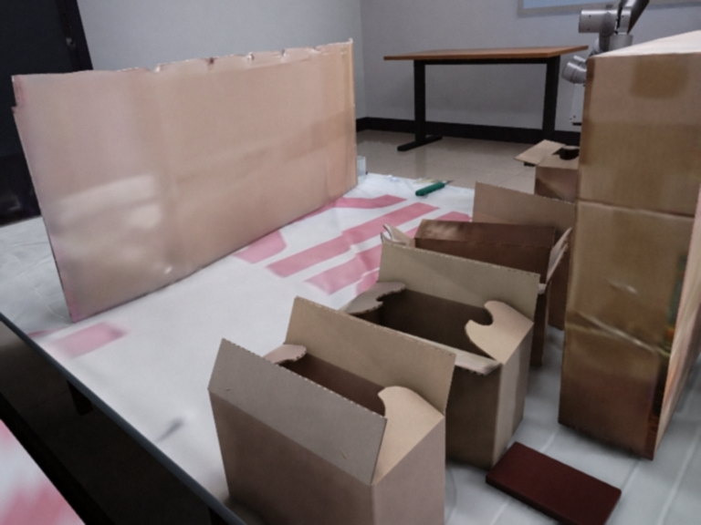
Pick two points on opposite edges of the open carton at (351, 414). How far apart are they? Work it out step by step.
Physical size ≈ 23.0 cm
Opposite edges: (211, 404), (445, 421)
Size in pixels = √((445 − 211)² + (421 − 404)²) = 235 px
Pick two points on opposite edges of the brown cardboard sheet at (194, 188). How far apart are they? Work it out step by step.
Physical size ≈ 42.0 cm
Opposite edges: (180, 62), (203, 268)
Size in pixels = √((203 − 180)² + (268 − 62)²) = 207 px
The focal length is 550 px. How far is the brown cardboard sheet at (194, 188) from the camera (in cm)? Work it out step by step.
Distance = focal length × physical size / size in pixels = 550 × 42.0 / 207 = 111.6 cm
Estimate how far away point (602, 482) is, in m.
0.567
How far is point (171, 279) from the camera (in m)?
1.118
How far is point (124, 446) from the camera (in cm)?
141.5
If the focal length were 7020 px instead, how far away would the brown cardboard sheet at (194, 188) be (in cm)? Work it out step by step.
Distance = focal length × physical size / size in pixels = 7020 × 42.0 / 207 = 1424.3 cm
